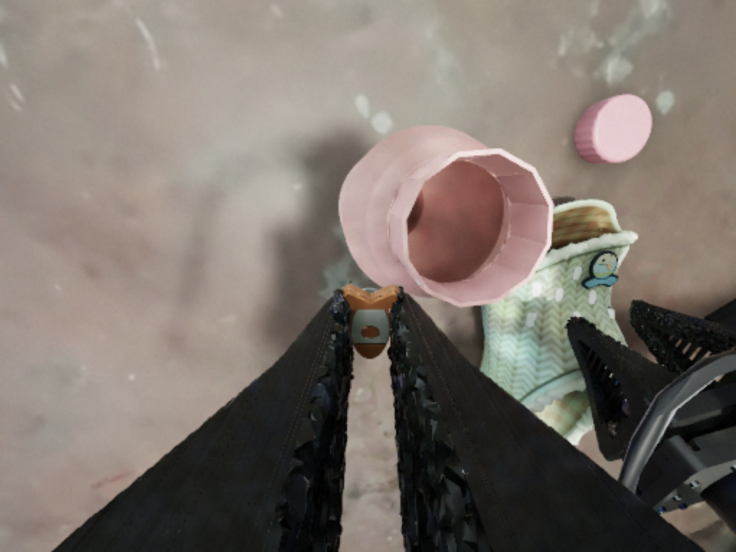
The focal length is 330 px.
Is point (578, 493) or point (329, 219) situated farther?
point (329, 219)

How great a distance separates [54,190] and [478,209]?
326mm

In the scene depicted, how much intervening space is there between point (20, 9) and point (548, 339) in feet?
1.50

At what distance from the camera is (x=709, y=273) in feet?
1.15

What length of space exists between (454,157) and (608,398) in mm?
191

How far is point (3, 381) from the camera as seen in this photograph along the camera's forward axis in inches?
11.85

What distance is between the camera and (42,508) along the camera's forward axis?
33.8cm

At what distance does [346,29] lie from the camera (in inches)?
10.20

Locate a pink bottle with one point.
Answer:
[477, 225]

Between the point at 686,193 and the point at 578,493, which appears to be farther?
the point at 686,193

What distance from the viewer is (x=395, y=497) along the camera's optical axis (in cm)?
38.3

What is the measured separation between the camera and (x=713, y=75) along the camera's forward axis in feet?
0.98

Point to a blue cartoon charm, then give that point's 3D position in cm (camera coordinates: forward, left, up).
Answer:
(604, 271), at (25.5, -18.2, 0.3)

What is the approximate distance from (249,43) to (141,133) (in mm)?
110

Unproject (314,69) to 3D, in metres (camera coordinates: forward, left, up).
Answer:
(0.264, 0.042, 0.164)

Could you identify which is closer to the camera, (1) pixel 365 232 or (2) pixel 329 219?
(1) pixel 365 232

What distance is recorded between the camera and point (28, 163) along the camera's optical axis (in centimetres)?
26.0

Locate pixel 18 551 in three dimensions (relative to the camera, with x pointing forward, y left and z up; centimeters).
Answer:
(34.8, 36.5, -28.7)

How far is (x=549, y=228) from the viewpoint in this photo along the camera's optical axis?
10.1cm
